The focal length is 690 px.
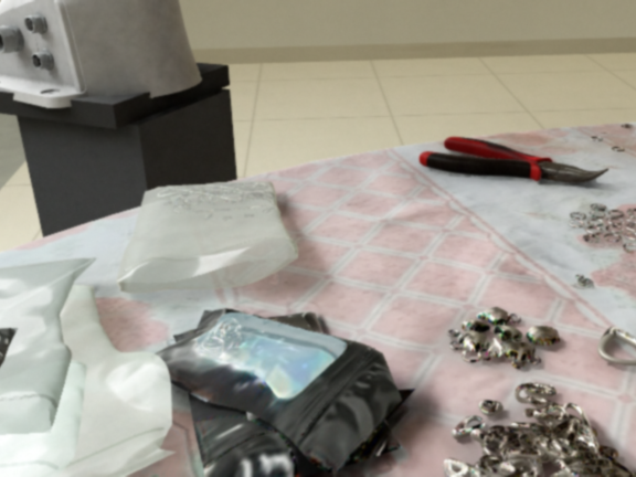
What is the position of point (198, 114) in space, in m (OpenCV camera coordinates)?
(-0.112, -0.117, 0.655)

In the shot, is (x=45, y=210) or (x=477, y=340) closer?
(x=477, y=340)

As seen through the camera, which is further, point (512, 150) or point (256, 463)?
point (512, 150)

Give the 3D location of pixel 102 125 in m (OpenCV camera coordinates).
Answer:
(-0.179, -0.094, 0.580)

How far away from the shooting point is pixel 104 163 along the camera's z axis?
618 millimetres

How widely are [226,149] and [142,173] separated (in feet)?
0.41

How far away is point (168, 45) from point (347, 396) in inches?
18.46

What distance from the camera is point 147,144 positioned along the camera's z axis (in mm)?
597

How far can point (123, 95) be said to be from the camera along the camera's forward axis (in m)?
0.59

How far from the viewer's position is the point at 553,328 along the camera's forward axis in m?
0.27

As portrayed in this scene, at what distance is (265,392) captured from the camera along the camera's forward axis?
23.1cm

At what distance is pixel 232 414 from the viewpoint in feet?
0.76

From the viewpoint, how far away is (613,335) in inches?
10.64

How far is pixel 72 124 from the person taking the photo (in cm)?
61.6

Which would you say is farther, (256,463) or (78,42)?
(78,42)

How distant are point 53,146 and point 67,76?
2.85 inches

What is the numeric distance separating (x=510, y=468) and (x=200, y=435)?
0.323 ft
